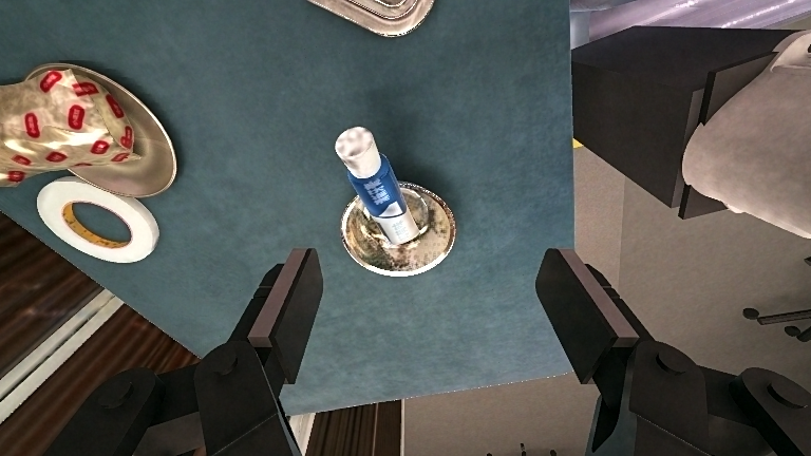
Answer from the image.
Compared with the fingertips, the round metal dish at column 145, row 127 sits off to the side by 28 centimetres to the left.
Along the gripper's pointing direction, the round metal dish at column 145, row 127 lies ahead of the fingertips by 22 centimetres.
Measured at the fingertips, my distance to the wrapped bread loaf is 35 centimetres.
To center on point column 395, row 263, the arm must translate left.
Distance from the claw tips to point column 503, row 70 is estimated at 24 centimetres.
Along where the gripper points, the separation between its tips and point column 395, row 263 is 19 centimetres.
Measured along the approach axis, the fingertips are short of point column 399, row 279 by 23 centimetres.
